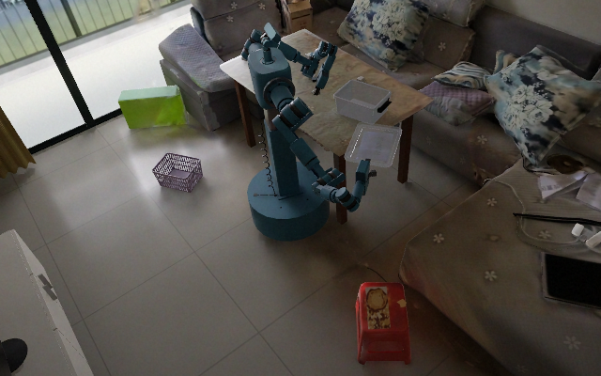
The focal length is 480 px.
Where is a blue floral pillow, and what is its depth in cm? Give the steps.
Location: (557, 96)
Edge pixels: (503, 128), (565, 68)
Apparent size = sqrt((565 - 503)**2 + (128 - 68)**2) = 86 px
Physical size ~ 56.0 cm
Distance from the camera = focal length * physical size / apparent size = 480 * 56.0 / 86 = 312.6 cm
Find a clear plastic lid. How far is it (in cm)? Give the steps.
Location: (380, 149)
Edge pixels: (350, 140), (397, 148)
Apparent size = sqrt((397 - 350)**2 + (148 - 140)**2) = 48 px
Physical size ~ 23.5 cm
Distance from the camera = focal length * physical size / apparent size = 480 * 23.5 / 48 = 235.0 cm
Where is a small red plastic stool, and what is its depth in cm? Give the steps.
Location: (382, 303)
Edge pixels: (381, 282), (384, 360)
Apparent size = sqrt((384 - 381)**2 + (360 - 282)**2) = 78 px
Physical size ~ 41.7 cm
Distance from the camera = focal length * physical size / apparent size = 480 * 41.7 / 78 = 256.6 cm
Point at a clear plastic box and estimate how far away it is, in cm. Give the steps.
Location: (347, 101)
Edge pixels: (335, 92), (386, 109)
Apparent size = sqrt((386 - 335)**2 + (109 - 92)**2) = 54 px
Physical size ~ 33.8 cm
Distance from the camera = focal length * physical size / apparent size = 480 * 33.8 / 54 = 300.4 cm
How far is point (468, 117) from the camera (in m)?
3.32
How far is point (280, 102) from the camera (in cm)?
242.4
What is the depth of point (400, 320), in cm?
249.4
